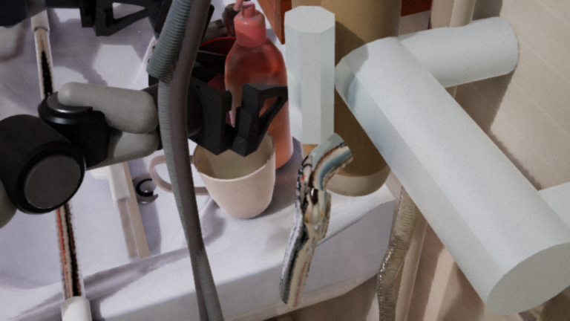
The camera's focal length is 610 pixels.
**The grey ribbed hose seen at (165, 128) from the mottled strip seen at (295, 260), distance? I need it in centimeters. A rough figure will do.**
14 cm

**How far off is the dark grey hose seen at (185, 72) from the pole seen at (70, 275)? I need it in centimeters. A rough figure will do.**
27 cm

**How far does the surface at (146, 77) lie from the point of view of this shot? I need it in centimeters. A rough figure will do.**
94 cm

